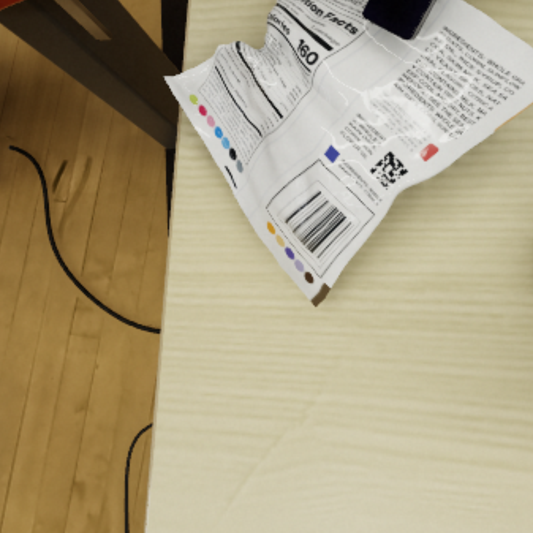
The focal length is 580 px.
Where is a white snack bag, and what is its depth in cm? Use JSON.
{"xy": [356, 106], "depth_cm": 21.8}
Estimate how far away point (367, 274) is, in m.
0.249
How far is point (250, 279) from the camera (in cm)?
25.7
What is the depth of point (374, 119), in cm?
21.6
